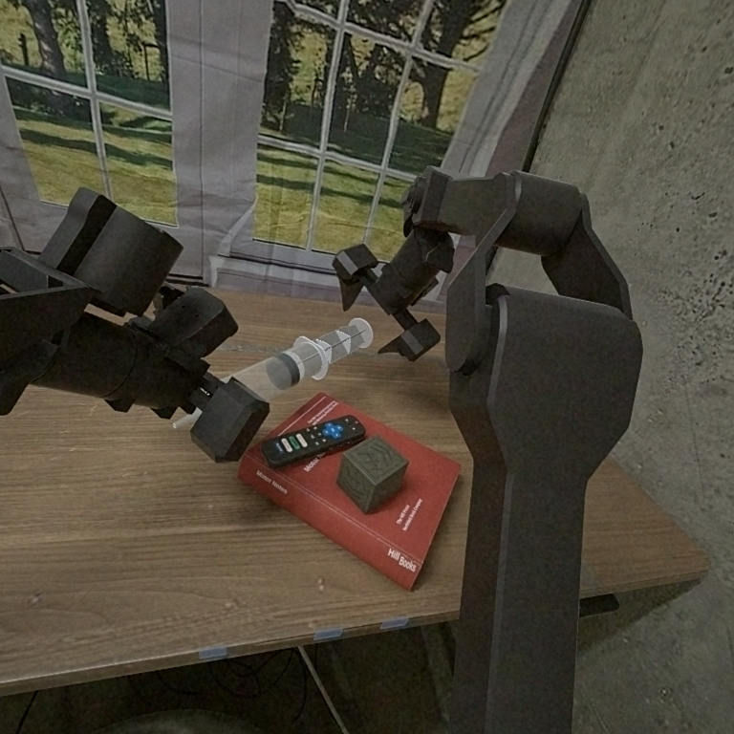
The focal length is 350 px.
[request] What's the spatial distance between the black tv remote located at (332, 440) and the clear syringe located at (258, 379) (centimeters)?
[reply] Roughly 11.8cm.
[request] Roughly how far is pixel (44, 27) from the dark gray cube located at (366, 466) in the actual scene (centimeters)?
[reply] Roughly 81.6cm.
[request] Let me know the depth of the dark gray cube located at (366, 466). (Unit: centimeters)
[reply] Roughly 37.4cm.
